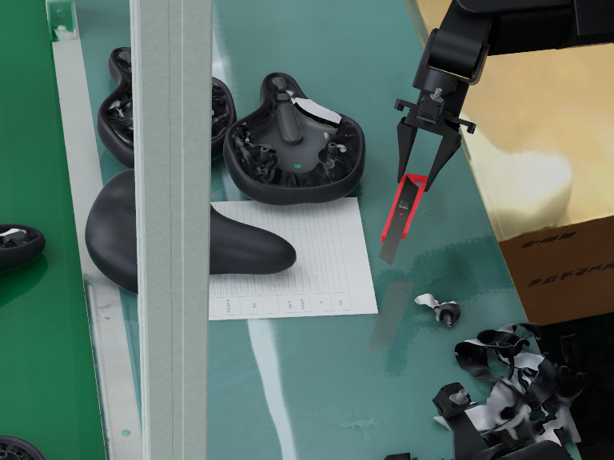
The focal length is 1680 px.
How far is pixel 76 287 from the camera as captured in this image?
2.140 m

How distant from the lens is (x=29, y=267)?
2.161m

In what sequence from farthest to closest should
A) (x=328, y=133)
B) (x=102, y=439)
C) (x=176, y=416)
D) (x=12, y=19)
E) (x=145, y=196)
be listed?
(x=12, y=19), (x=328, y=133), (x=102, y=439), (x=176, y=416), (x=145, y=196)

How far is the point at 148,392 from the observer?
1.091 metres

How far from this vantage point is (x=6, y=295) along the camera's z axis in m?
2.124

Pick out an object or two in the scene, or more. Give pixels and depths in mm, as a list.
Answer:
- metal frame post (166, 413): 1108 mm
- curled black offcut (501, 339): 2073 mm
- grey offcut (554, 428): 1984 mm
- utility knife (400, 220): 2090 mm

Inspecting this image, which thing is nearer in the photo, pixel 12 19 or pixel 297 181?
pixel 297 181

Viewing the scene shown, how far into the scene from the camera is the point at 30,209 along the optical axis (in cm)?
223.8

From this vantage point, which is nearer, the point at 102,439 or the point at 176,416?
the point at 176,416

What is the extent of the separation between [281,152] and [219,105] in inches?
4.47

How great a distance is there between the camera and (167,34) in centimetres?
89.2

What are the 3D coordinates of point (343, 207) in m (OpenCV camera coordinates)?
(0.049, -0.030, 2.250)

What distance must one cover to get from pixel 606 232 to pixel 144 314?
5.429 ft

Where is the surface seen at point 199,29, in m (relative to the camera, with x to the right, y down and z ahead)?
(-0.057, -0.107, 0.893)

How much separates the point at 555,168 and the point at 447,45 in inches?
21.47

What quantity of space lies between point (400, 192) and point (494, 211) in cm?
41.7

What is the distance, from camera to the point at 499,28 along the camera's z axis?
214.9 cm

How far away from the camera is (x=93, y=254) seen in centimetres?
210.3
